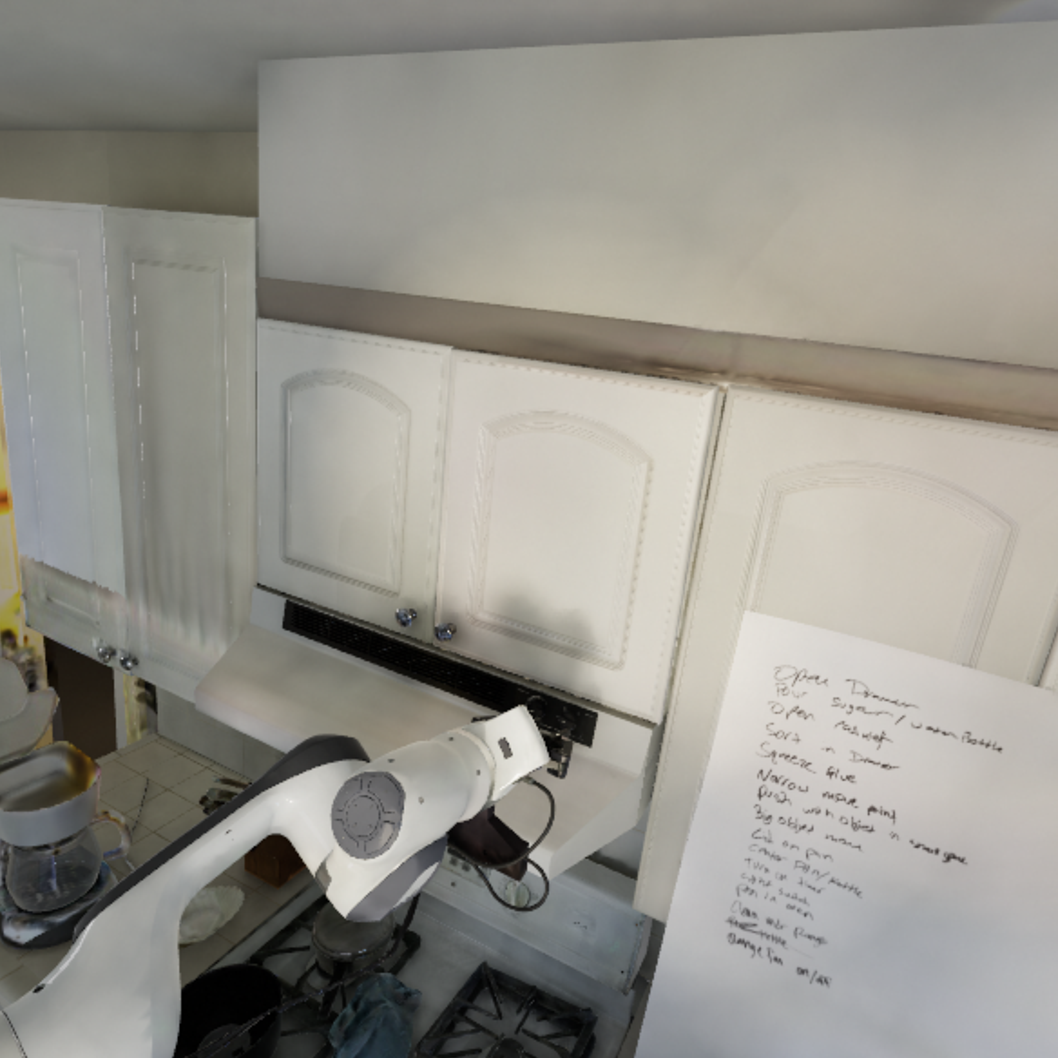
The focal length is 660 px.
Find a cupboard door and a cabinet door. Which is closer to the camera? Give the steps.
Cupboard door: at (183, 442), depth ≈ 117.7 cm
Cabinet door: at (607, 558), depth ≈ 86.6 cm
Compare the depths: 86.6 < 117.7
Answer: cabinet door
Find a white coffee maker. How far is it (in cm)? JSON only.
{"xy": [64, 787], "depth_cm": 136.5}
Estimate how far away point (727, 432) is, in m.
0.77
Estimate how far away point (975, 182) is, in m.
0.65
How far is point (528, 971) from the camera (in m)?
1.36
